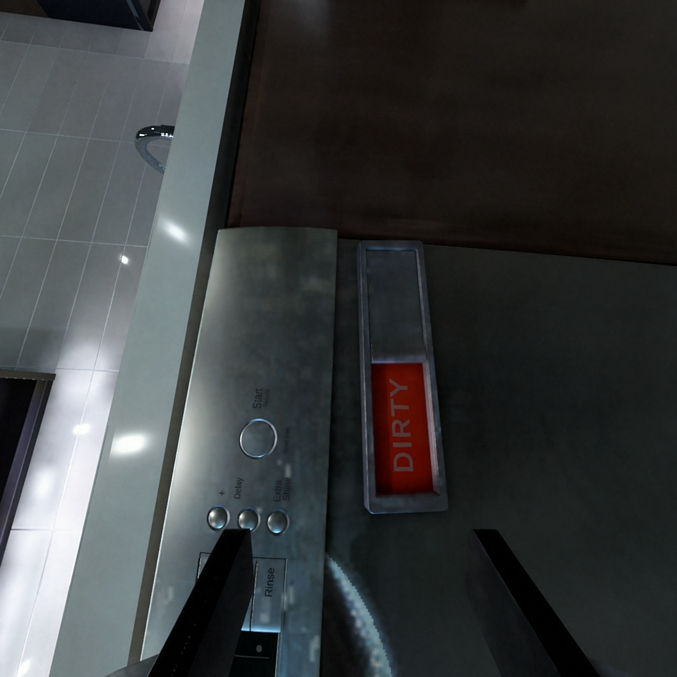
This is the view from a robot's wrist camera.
depth reading for the dirty sign magnet located at column 398, row 441: 15.8 cm
sensor-to-pixel column 122, row 34 distance: 101.2 cm
range to pixel column 638, row 309: 20.8 cm
3D distance between pixel column 638, row 309 and the dirty sign magnet located at column 398, row 441: 23.2 cm
closest to lens, pixel column 196, row 625 or pixel column 353, row 276: pixel column 196, row 625
direct distance pixel column 63, row 351–pixel column 196, row 625: 103.5 cm
